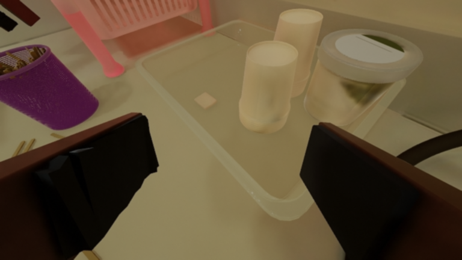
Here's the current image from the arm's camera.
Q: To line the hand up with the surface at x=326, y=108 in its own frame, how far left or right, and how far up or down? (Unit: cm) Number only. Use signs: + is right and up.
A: +12.0, -1.6
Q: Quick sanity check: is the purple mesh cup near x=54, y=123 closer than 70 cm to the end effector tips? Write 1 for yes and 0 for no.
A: 1
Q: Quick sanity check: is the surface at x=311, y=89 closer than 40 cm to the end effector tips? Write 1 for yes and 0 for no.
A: 1
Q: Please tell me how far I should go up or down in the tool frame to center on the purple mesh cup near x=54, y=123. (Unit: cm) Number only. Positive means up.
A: -4.7
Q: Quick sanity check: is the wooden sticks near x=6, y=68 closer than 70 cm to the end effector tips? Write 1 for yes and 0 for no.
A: 1
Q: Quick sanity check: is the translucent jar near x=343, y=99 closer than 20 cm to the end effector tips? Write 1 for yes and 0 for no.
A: 1
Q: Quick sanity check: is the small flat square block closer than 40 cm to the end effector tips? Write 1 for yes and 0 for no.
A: 1
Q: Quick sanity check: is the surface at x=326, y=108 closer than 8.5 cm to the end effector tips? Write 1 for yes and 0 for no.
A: 0
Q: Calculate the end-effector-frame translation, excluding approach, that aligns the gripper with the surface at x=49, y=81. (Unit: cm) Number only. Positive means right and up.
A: -24.7, +1.5
